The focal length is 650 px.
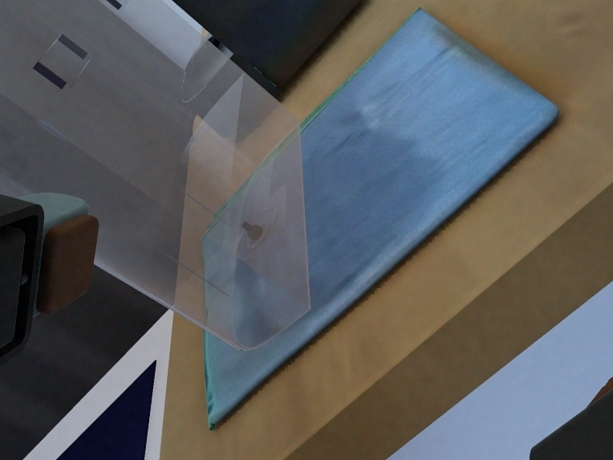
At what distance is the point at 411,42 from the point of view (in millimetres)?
360

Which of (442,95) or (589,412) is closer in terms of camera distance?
(589,412)

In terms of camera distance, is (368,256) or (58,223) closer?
(58,223)

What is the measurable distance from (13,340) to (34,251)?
0.019 metres

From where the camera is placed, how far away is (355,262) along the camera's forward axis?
269 mm

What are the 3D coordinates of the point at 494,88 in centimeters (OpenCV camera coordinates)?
(7.7, -5.8, 26.5)

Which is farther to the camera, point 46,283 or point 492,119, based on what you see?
point 492,119

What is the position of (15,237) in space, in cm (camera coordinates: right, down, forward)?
(-5.2, 0.1, 11.6)

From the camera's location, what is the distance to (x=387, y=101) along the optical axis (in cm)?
33.9

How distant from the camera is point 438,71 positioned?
1.029 ft

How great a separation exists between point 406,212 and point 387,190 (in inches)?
0.96

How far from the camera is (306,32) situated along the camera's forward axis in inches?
18.95

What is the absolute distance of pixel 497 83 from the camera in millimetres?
266

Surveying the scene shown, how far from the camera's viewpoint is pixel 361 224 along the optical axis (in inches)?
11.16

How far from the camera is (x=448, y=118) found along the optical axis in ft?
0.918

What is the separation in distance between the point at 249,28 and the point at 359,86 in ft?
0.441
